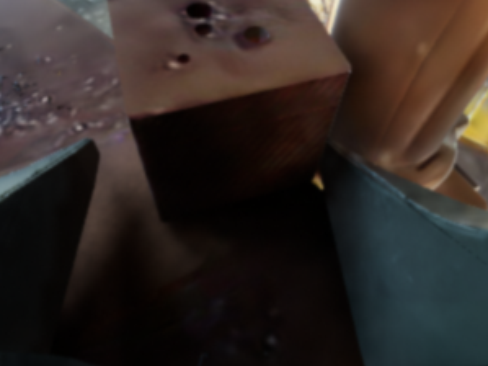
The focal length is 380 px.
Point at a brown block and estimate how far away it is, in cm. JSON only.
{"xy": [229, 121], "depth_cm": 11.0}
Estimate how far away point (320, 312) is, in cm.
12.7
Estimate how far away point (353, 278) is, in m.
0.12
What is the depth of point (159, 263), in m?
0.14
